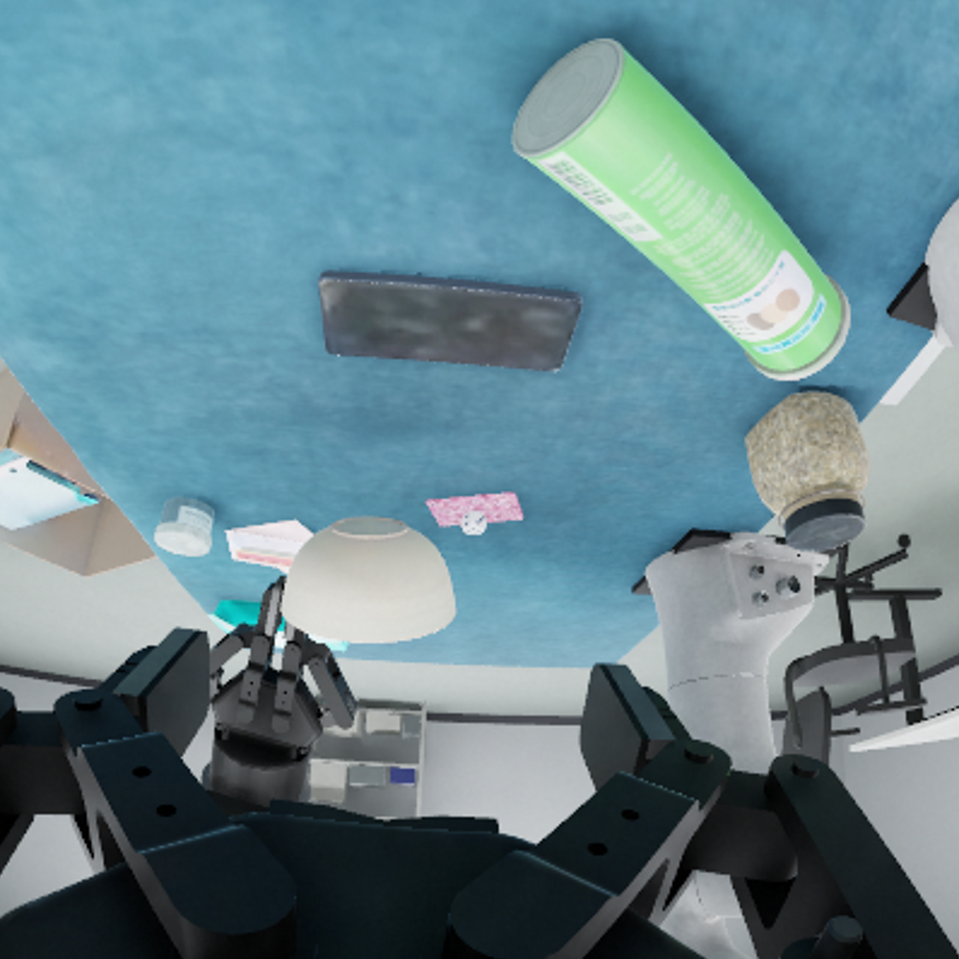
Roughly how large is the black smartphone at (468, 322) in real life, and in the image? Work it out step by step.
Real span ≈ 15.6 cm
Opposite edges: (321, 311), (573, 330)
Apparent span = √((573 − 321)² + (330 − 311)²) = 253 px
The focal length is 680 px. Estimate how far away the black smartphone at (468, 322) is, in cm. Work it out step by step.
Distance from the camera = focal length × real span / apparent span = 680 × 15.6 / 253 = 41.9 cm
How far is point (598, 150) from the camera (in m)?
0.228
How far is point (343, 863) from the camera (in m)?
0.073
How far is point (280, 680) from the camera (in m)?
0.451
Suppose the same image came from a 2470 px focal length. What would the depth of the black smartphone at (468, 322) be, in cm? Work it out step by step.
Distance from the camera = focal length × real span / apparent span = 2470 × 15.6 / 253 = 152.3 cm
